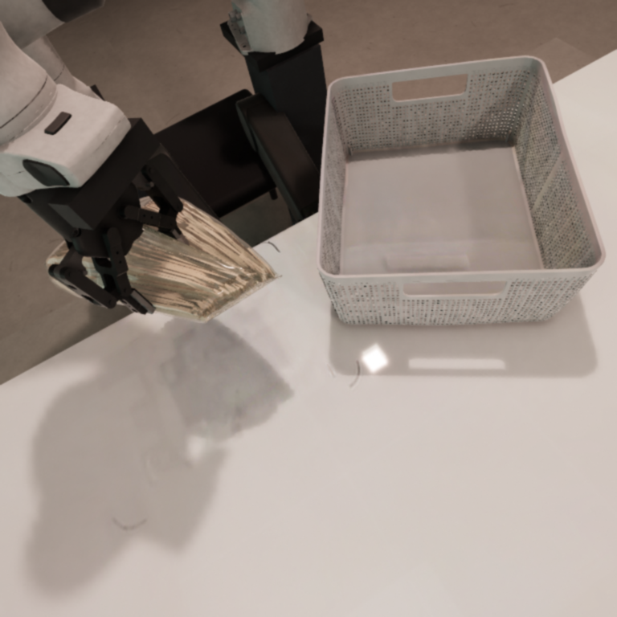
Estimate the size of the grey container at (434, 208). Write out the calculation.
True size ≈ 30.3 cm
Edges: (318, 211), (582, 182)
Size in pixels = √((582 − 318)² + (211 − 182)²) = 266 px
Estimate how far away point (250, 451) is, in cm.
56.5
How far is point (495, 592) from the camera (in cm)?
45.7
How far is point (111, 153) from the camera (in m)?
0.341
